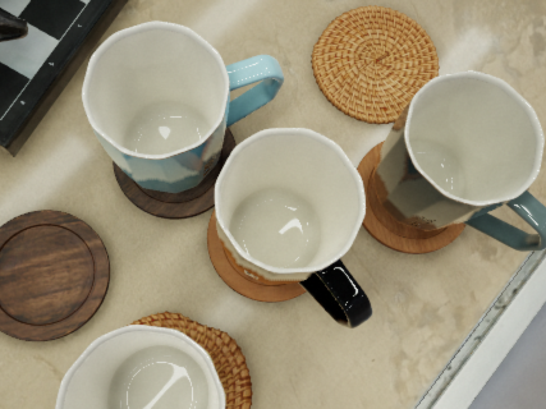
Depth of the gray cup at [426, 177] from the viewer? (in millimetres) 355
Depth of the surface at [265, 125] from the viewer? (in millimetres) 482
Depth of the light blue cup at [177, 136] from the viewer? (in millimetres) 458
Depth of the black cup at [292, 217] from the viewer? (in millimetres) 452
Depth of the surface at [23, 263] from the viewer? (in millimetres) 436
Depth of the surface at [1, 285] from the viewer? (in millimetres) 432
Can you tell how far the dark brown wooden coaster at [45, 252] is from the camera? (in millimetres) 440
How far off is the surface at [21, 381] from whoever took this picture? (in millimetres) 424
